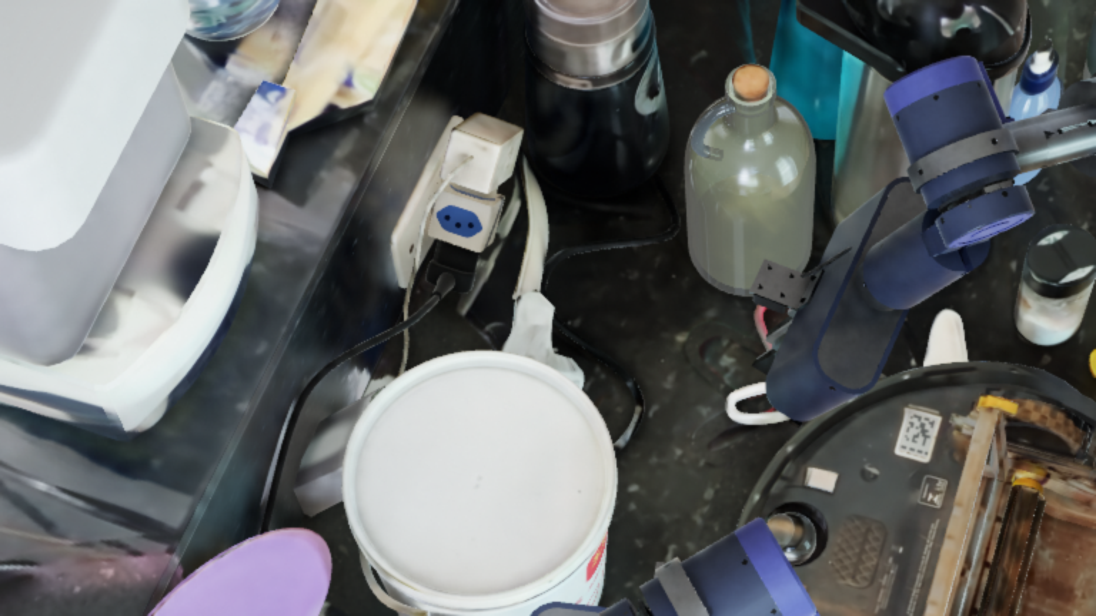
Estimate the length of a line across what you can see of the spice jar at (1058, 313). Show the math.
Actual span ≈ 4.9 cm
Endpoints: (1016, 305), (1081, 318)
Span in pixels = sqrt((1081 - 1016)^2 + (318 - 305)^2) = 66 px
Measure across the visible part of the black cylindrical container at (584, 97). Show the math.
Actual span ≈ 10.7 cm
Endpoints: (525, 99), (664, 95)
Span in pixels = sqrt((664 - 525)^2 + (99 - 95)^2) = 139 px
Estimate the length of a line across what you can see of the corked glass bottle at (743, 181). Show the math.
Actual span ≈ 9.5 cm
Endpoints: (685, 181), (814, 181)
Span in pixels = 814 - 685 = 129 px
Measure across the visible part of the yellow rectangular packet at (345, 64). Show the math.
Actual span ≈ 6.8 cm
Endpoints: (298, 45), (385, 81)
Span in pixels = sqrt((385 - 298)^2 + (81 - 45)^2) = 94 px
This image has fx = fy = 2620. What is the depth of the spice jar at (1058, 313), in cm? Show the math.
Depth = focal length * actual span / span in pixels = 2620 * 4.9 / 66 = 194.5 cm
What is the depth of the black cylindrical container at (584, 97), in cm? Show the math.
Depth = focal length * actual span / span in pixels = 2620 * 10.7 / 139 = 201.7 cm
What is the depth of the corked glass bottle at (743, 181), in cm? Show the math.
Depth = focal length * actual span / span in pixels = 2620 * 9.5 / 129 = 192.9 cm
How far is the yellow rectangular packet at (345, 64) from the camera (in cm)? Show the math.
Depth = focal length * actual span / span in pixels = 2620 * 6.8 / 94 = 189.5 cm
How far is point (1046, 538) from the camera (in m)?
1.860
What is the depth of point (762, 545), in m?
1.371
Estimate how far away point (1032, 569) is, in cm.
184.7
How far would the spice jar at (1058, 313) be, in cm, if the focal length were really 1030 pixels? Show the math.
Depth = focal length * actual span / span in pixels = 1030 * 4.9 / 66 = 76.5 cm
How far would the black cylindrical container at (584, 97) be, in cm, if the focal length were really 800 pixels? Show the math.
Depth = focal length * actual span / span in pixels = 800 * 10.7 / 139 = 61.6 cm
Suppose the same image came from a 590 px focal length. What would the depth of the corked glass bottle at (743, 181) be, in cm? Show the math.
Depth = focal length * actual span / span in pixels = 590 * 9.5 / 129 = 43.4 cm
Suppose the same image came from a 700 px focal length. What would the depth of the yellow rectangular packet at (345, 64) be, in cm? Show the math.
Depth = focal length * actual span / span in pixels = 700 * 6.8 / 94 = 50.6 cm
